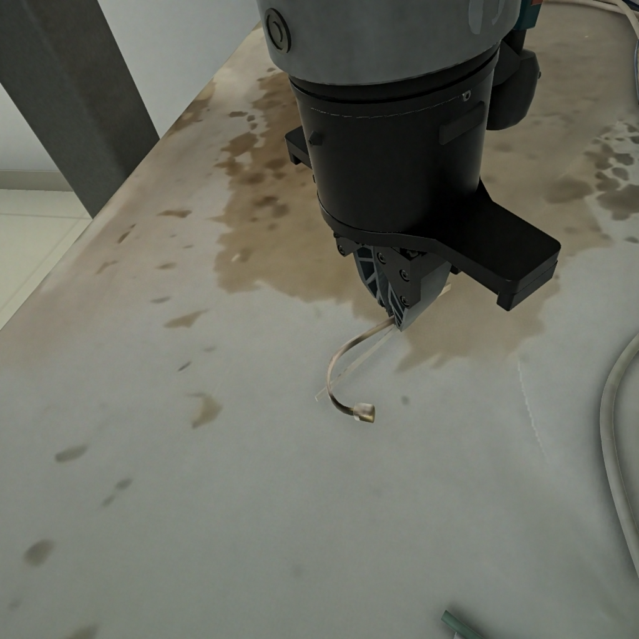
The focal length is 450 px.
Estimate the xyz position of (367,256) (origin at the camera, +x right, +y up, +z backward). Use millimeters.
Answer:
(25, 33, -232)

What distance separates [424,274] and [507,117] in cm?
7.3

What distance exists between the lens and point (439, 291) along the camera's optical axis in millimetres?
230

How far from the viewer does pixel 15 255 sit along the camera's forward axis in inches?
65.25

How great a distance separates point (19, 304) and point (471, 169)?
1.685 meters

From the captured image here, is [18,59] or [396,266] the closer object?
[396,266]

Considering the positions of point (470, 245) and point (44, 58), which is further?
point (44, 58)

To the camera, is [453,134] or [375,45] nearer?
[375,45]

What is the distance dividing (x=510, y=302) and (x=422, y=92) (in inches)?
2.90

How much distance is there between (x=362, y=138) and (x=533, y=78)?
0.310ft

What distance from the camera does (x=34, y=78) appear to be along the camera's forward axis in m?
0.503

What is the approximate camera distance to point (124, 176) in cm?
59.6

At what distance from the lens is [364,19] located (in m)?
0.107

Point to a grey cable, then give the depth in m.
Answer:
(606, 417), 0.241 m

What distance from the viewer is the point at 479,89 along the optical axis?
135 millimetres

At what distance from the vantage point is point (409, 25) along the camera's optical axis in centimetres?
10.8

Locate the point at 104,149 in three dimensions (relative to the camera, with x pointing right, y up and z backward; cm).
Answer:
(-27.0, 21.4, -56.4)

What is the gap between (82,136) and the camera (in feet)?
1.818
